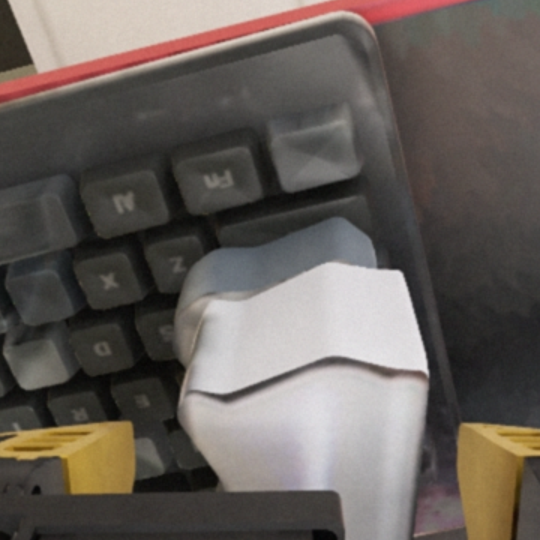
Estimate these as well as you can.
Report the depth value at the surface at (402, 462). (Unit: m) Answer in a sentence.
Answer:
The distance from the camera to the surface at (402, 462) is 0.154 m.
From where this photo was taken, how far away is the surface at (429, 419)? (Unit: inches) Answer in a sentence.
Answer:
The camera is separated from the surface at (429, 419) by 9.4 in.
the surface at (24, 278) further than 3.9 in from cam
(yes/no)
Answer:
yes
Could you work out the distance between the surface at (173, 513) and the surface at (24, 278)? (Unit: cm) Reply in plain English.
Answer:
Straight-line distance, the surface at (173, 513) to the surface at (24, 278): 11.0 cm.
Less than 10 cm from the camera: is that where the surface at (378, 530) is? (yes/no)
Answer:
no
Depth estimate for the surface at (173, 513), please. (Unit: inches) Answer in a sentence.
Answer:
From the lens, the surface at (173, 513) is about 4.8 in away.
